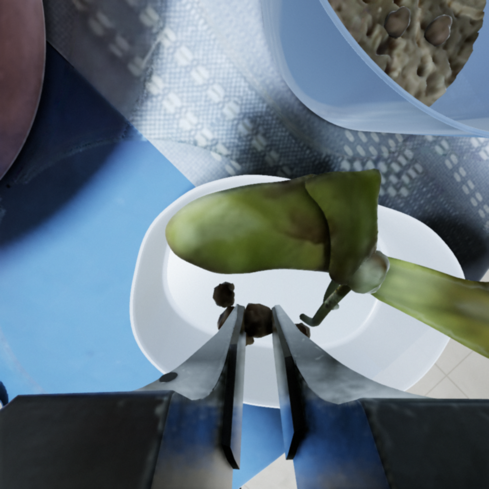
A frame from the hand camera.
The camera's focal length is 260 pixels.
Operator: tool tip to the soil crumb near (397, 22), distance please
Answer in millimeters.
Robot: 168 millimetres
